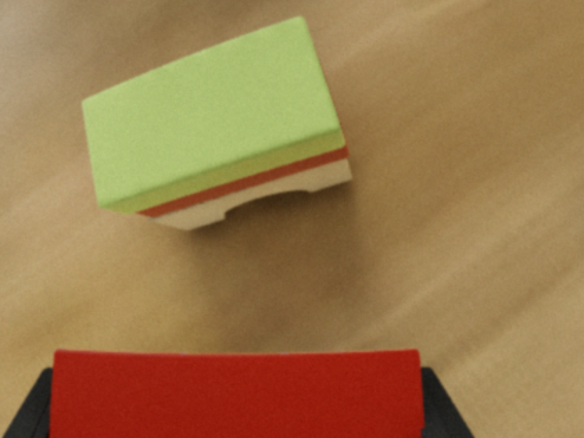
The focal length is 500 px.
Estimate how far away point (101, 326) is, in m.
0.182
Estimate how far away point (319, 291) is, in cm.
16.0
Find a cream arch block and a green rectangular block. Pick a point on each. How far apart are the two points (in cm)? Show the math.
Cream arch block: pixel (315, 183), depth ≈ 15.2 cm
Green rectangular block: pixel (233, 99), depth ≈ 10.9 cm
Offset in the image plane ≈ 2.9 cm
Depth offset = 15.2 - 10.9 = 4.3 cm
Total distance = √(offset in the image plane² + depth offset²) = √(2.9² + 4.3²) = 5.2 cm
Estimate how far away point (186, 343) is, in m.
0.172
